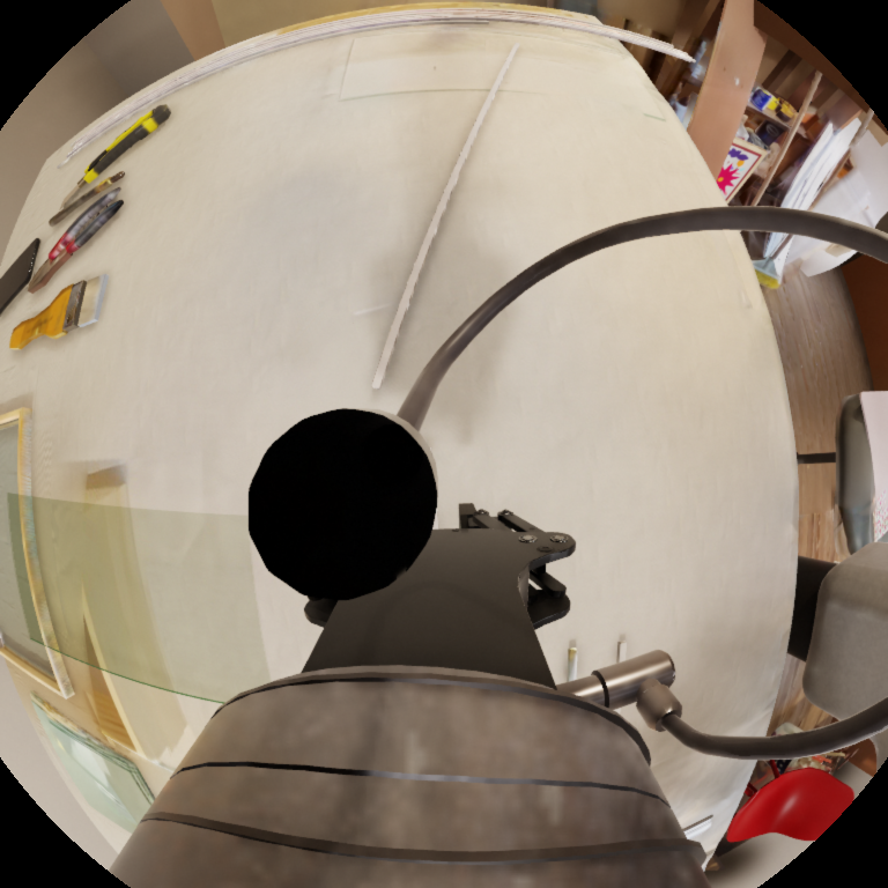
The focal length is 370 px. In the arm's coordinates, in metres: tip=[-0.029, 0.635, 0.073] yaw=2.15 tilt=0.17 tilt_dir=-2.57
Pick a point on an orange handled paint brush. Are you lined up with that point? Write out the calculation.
Orange handled paint brush: pixel (83, 303)
Where the gripper would land: (438, 510)
Offset right in the image: about -0.343 m
Offset up in the image: about 0.174 m
Image right, in the arm's axes = (cos(yaw), sin(yaw)) = (cos(2.15), sin(2.15)) = (-0.547, 0.837)
Image up, in the arm's axes = (-sin(yaw), cos(yaw)) = (-0.837, -0.547)
Move = offset right * image right + offset up * image up = -0.343 * (-0.547, 0.837) + 0.174 * (-0.837, -0.547) = (0.042, -0.382) m
New position = tip + move = (-0.029, 0.635) + (0.042, -0.382) = (0.013, 0.253) m
Length of the move = sqrt(0.042^2 + (-0.382)^2) = 0.384 m
Lined up (within 0.02 m)? 0.384 >= 0.02, so no
